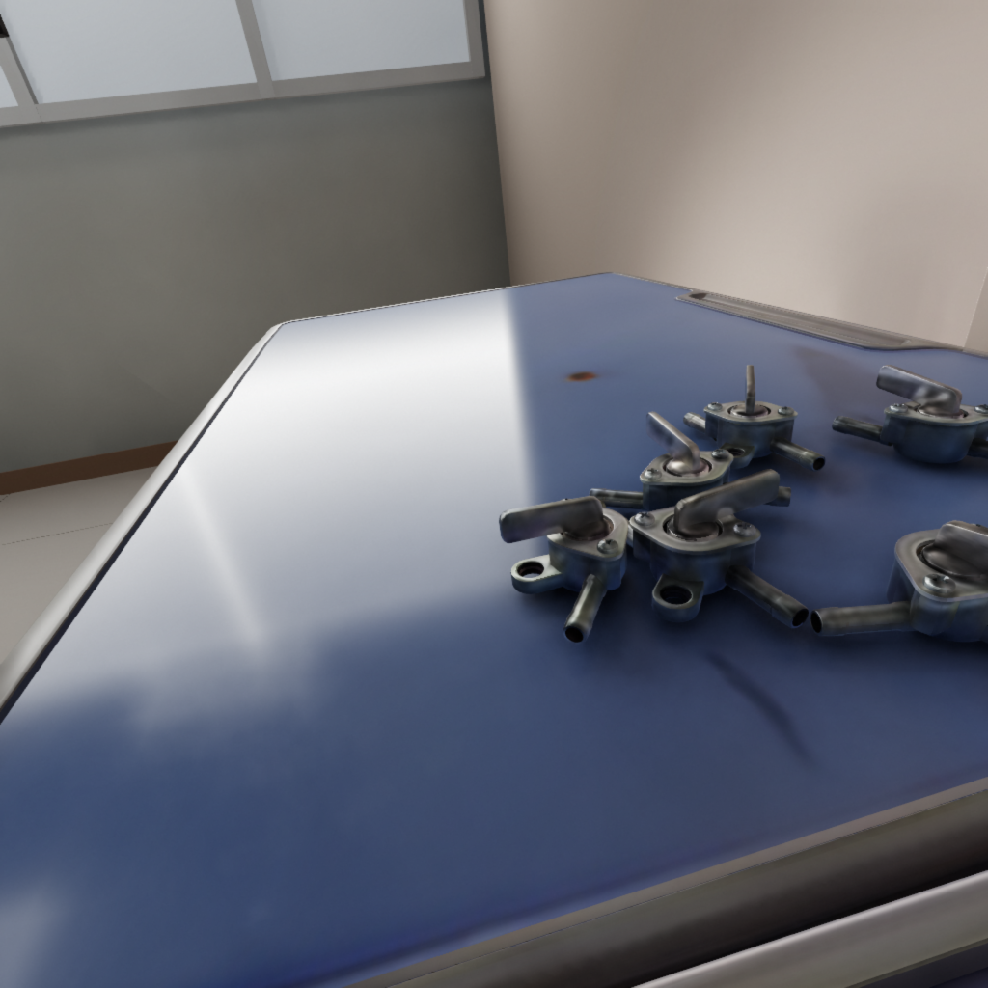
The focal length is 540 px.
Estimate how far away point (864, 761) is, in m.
0.092
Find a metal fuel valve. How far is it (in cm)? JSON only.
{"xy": [930, 420], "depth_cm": 16.7}
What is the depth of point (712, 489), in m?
0.129
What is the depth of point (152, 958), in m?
0.079
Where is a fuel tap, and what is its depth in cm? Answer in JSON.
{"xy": [953, 594], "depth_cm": 10.3}
